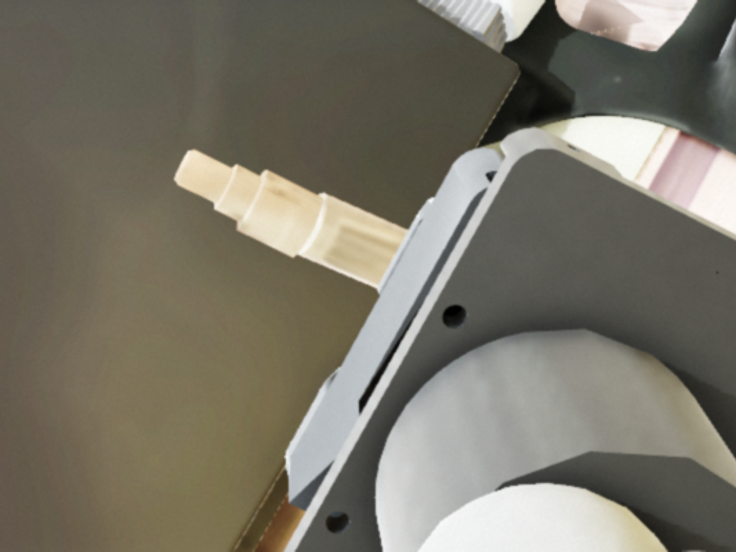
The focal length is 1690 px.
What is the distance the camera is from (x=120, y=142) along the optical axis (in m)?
0.449

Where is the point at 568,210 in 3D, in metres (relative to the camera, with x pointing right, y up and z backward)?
(0.031, 0.010, -0.262)

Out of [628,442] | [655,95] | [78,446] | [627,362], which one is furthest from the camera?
[655,95]

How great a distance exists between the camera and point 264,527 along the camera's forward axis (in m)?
0.426

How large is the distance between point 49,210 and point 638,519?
0.808 feet

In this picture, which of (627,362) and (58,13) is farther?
(58,13)

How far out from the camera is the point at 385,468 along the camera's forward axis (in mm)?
268

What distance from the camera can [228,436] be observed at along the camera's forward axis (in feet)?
1.394

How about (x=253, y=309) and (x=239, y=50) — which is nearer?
(x=253, y=309)

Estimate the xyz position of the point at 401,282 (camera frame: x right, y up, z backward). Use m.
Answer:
(0.006, -0.001, -0.289)

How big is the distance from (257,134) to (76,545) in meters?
0.124

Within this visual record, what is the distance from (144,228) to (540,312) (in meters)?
0.195

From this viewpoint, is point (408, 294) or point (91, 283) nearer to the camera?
point (408, 294)

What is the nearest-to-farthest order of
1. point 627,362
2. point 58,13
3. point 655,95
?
point 627,362 < point 58,13 < point 655,95

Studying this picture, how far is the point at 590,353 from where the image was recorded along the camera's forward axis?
25.9 centimetres

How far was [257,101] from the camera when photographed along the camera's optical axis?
46.4cm

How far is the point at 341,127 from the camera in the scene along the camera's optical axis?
468 mm

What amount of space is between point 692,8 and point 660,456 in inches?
12.35

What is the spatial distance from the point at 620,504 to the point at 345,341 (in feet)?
0.718

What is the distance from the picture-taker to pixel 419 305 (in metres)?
0.271

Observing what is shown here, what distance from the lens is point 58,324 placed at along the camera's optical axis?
0.425 m

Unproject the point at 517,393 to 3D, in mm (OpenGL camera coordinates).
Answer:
(22, -17, -248)

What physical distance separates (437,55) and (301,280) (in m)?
0.084
